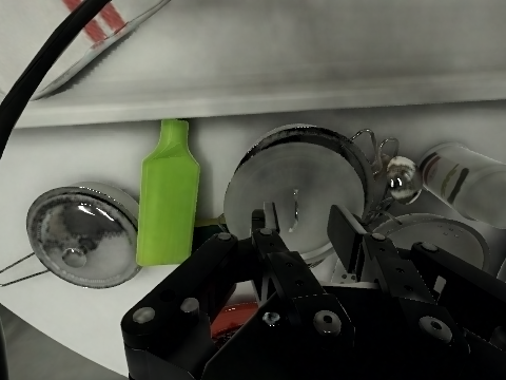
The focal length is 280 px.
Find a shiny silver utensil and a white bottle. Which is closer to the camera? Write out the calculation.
Shiny silver utensil: at (399, 171), depth ≈ 20.1 cm
White bottle: at (475, 176), depth ≈ 17.0 cm
Compare the depths: 17.0 < 20.1
Closer to the camera: white bottle
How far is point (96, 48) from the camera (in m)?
0.18
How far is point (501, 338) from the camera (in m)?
0.08
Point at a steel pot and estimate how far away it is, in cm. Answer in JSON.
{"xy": [367, 175], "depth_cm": 18.7}
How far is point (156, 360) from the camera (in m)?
0.07
